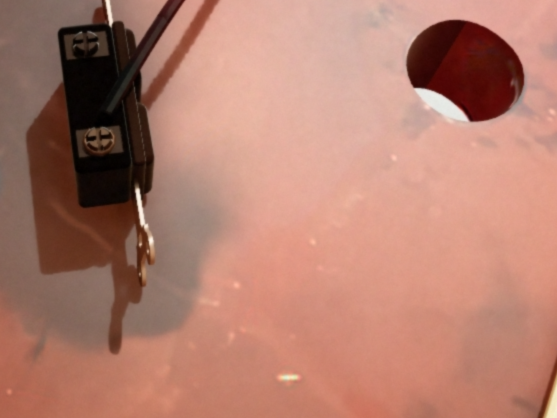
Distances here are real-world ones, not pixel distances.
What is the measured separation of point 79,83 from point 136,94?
0.019m

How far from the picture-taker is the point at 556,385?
27.7 cm

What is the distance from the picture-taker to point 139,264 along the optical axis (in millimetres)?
271

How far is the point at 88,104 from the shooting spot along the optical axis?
0.260 m

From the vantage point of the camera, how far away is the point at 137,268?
276 millimetres

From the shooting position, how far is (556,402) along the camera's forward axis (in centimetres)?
27.5

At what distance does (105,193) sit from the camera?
27.2 cm

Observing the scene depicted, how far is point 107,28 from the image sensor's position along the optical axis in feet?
0.887

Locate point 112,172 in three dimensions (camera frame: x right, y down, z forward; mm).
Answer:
(-48, -10, 258)

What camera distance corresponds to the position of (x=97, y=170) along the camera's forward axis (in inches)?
10.03

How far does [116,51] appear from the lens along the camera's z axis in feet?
0.880

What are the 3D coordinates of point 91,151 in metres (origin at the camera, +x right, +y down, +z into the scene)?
(-0.053, -0.016, 0.253)

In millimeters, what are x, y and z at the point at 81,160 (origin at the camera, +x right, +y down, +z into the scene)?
(-56, -14, 254)
